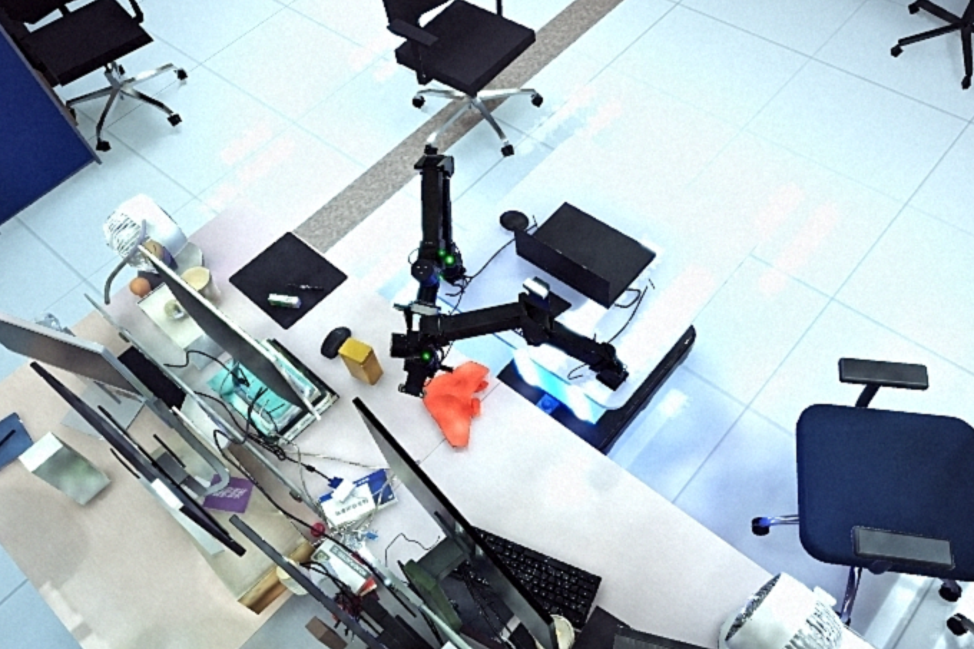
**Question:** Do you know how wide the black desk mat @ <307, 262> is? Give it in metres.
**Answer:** 0.25 m

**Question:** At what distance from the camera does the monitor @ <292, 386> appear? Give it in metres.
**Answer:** 1.75 m

